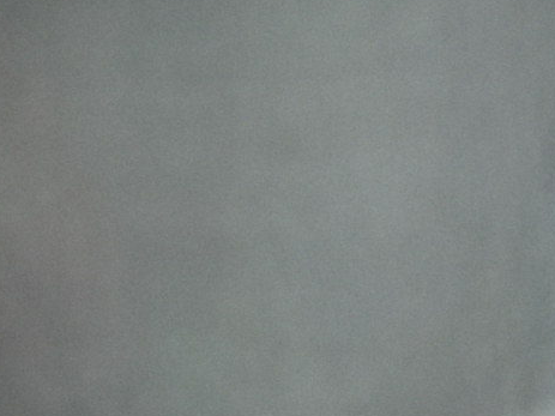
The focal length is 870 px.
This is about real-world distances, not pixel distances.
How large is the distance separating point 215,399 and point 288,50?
0.036 meters

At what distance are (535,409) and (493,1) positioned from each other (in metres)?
0.044

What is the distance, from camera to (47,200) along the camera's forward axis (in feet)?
0.231

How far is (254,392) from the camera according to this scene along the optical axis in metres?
0.083

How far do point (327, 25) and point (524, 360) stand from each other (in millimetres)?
40

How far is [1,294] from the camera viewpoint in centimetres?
7.5

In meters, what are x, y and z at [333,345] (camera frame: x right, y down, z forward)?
(0.005, 0.013, 0.080)

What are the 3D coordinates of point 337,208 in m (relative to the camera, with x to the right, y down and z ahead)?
(0.005, 0.000, 0.072)

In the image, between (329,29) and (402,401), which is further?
(402,401)

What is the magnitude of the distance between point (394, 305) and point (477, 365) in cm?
1.2

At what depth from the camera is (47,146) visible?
68 mm

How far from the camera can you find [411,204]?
0.073m

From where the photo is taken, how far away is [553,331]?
3.23 inches

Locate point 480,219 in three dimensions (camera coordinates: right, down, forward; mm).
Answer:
(17, 1, 74)

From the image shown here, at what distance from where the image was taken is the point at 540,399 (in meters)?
0.087

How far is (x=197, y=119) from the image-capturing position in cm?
6.7

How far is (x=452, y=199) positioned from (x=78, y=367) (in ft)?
0.121

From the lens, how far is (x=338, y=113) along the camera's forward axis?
0.222 ft
